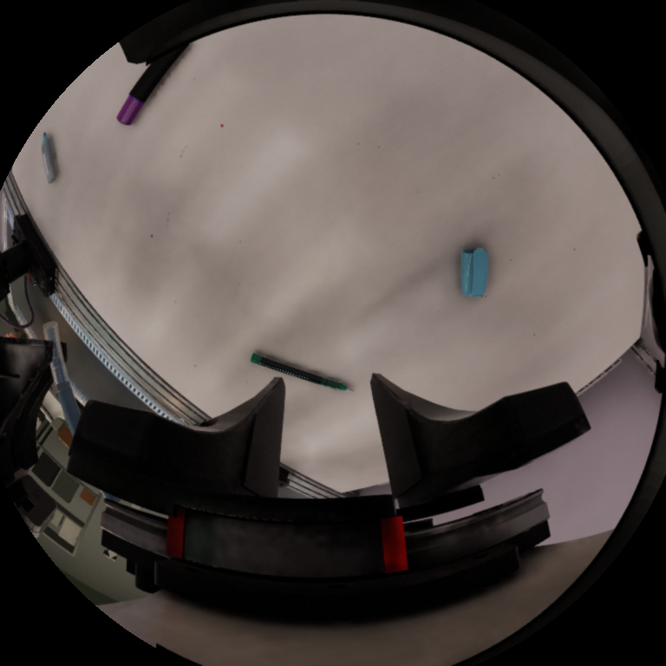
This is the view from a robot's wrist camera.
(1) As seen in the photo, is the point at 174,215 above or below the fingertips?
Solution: The point at 174,215 appears above the fingertips in the photo.
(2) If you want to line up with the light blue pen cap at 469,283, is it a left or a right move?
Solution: For the light blue pen cap at 469,283, it's right.
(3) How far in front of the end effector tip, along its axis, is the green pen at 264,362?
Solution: The green pen at 264,362: 86 millimetres.
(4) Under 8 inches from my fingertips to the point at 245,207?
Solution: Yes
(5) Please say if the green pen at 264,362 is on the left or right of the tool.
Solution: Left, that's it.
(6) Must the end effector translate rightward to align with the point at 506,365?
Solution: Yes
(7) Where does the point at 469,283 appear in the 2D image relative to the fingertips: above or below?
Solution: In the 2D image, the point at 469,283 is above the fingertips.
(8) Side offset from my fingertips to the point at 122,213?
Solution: 229 millimetres left, roughly.
